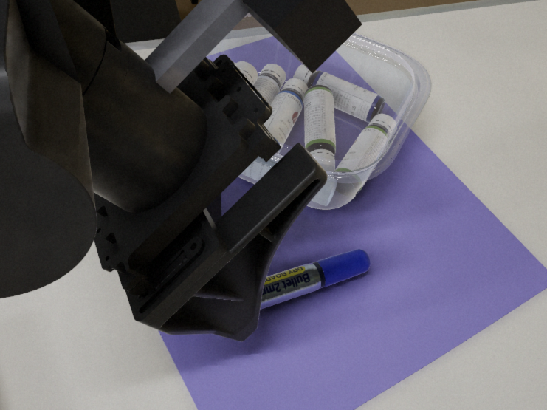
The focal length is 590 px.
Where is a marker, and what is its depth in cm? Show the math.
Location: (281, 289)
Endpoints: (284, 270), (293, 297)
Size in the image = √((293 - 284)² + (297 - 270)²) = 28 px
Real size ≈ 1.8 cm
Distance = focal length × real size / size in the image = 590 × 1.8 / 28 = 37.9 cm
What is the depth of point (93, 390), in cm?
34.9
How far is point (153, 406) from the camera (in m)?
0.346
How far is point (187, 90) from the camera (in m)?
0.276
